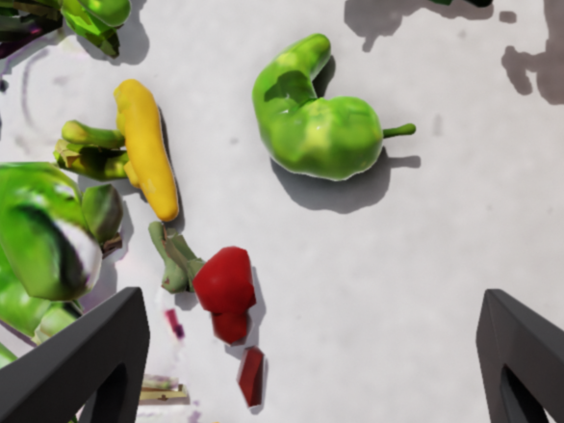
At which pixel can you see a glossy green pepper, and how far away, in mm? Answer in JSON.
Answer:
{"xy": [302, 145], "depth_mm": 210}

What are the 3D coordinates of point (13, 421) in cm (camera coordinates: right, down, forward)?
(-3.1, 2.5, 6.8)

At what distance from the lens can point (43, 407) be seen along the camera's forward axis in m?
0.075

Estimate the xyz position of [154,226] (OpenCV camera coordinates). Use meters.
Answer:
(-0.053, 0.006, 0.239)

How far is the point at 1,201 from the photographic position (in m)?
0.232

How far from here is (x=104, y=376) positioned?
3.69 inches

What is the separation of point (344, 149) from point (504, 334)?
0.393ft

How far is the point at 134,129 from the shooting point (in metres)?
0.239

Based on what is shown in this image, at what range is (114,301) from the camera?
0.103m

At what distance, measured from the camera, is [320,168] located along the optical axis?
214 mm

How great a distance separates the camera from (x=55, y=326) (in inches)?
8.55

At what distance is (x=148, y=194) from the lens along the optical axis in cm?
23.9
